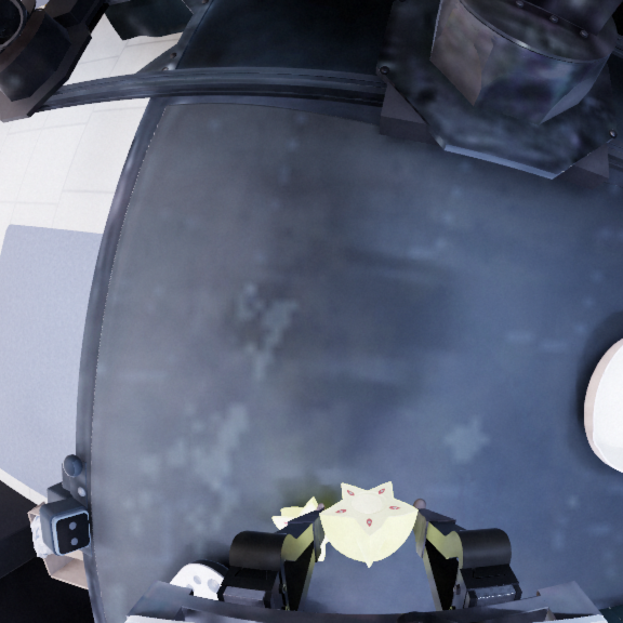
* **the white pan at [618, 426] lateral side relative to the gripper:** Right.
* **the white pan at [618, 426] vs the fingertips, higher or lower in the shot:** Higher.
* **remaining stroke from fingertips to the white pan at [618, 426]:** 7.4 cm.
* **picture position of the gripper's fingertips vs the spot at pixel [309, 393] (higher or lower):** Lower.
